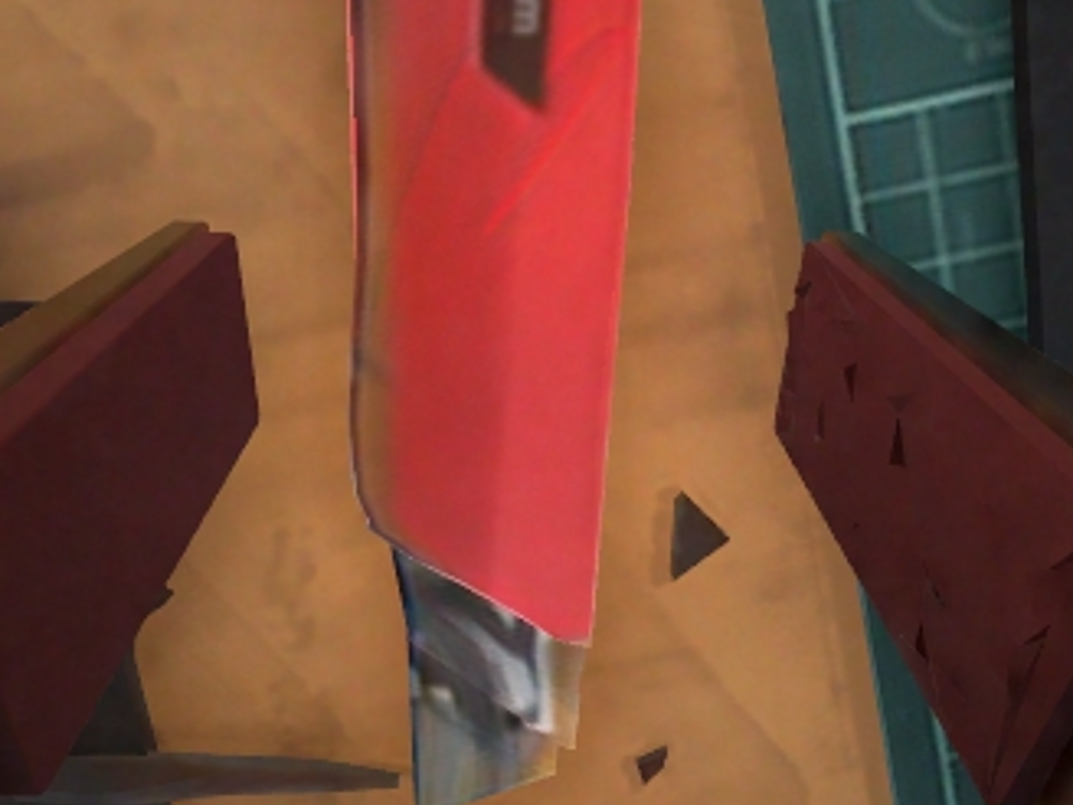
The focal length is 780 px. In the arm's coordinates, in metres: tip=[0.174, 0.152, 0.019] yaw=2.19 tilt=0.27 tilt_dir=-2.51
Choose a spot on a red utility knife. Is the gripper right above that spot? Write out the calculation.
Red utility knife: at (489, 76)
Going straight down, the gripper lands at: (514, 319)
Error right in the image ≈ -0.003 m
Error up in the image ≈ 0.027 m
Image right, in the arm's axes = (cos(yaw), sin(yaw)) = (cos(2.19), sin(2.19)) = (-0.580, 0.814)
Image up, in the arm's axes = (-sin(yaw), cos(yaw)) = (-0.814, -0.580)
Move = error right × image right + error up × image up = -0.003 × (-0.580, 0.814) + 0.027 × (-0.814, -0.580) = (-0.020, -0.018) m
Target = tip + move = (0.174, 0.152) + (-0.020, -0.018) = (0.154, 0.134) m
Length of the move = √((-0.020)² + (-0.018)²) = 0.027 m
Lined up (within 0.02 m)? 0.027 ≥ 0.02, so no
